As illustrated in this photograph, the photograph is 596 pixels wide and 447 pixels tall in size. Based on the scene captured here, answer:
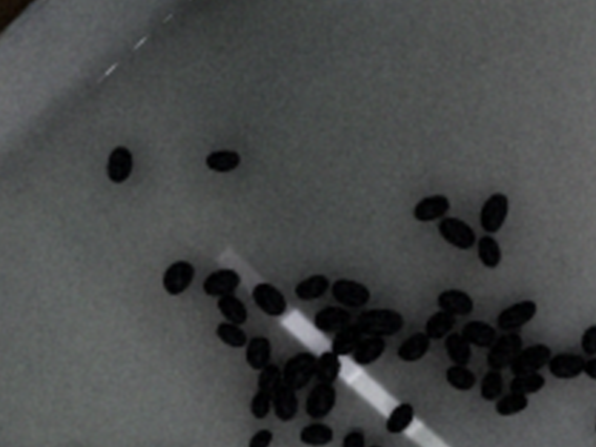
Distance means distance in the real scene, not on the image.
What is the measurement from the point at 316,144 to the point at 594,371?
0.295 feet

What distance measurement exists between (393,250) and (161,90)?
0.07m

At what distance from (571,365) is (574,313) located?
1.3 cm

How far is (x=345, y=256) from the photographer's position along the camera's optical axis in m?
0.16

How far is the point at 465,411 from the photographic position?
170 mm

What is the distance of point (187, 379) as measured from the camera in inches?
6.85

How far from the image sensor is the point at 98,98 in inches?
6.16

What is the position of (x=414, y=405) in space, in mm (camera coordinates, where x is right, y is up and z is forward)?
(30, -47, 170)

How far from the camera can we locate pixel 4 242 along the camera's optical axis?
0.554ft

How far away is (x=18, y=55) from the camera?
5.13 inches

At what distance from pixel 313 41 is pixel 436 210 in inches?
1.85

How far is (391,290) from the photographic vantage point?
0.533ft

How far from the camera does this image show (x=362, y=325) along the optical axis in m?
0.16

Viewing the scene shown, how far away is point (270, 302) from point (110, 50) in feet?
0.23

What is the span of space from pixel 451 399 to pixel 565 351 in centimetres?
3.2

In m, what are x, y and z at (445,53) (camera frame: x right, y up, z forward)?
(0.033, 0.038, 0.147)

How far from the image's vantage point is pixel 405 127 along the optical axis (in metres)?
0.15

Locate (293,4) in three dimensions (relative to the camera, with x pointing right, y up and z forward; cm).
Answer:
(-0.1, 4.9, 14.7)
